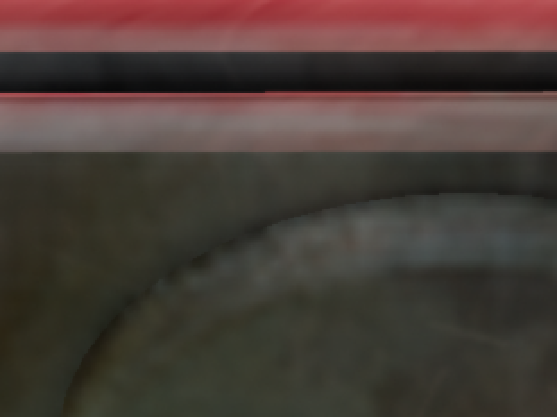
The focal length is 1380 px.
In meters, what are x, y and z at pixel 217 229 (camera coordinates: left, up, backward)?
(0.003, -0.001, -0.069)

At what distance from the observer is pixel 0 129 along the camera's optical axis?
0.067 metres

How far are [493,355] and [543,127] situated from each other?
0.043 feet

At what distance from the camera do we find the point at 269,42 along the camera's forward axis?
67 millimetres

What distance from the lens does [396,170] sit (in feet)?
0.217

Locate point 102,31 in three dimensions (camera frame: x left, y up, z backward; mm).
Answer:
(8, 9, -68)

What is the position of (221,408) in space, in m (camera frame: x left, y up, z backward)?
(0.003, -0.011, -0.075)

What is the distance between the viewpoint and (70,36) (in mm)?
68

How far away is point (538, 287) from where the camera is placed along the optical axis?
6.8 centimetres

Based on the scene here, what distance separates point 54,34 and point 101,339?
1.7 centimetres

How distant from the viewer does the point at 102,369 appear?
0.247 feet

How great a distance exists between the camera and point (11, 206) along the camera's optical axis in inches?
2.72

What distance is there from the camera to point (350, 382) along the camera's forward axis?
2.88 inches

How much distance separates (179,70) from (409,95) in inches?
0.45

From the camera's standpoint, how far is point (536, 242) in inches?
2.63
